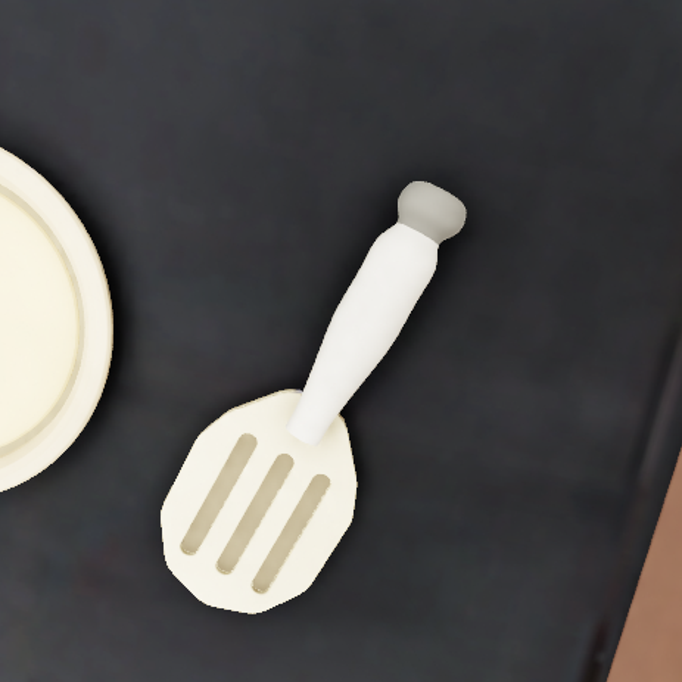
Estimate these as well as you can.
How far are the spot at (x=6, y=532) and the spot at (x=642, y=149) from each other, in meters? about 0.267 metres
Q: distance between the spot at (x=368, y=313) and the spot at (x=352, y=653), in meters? about 0.135 metres
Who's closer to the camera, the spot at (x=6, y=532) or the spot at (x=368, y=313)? the spot at (x=368, y=313)
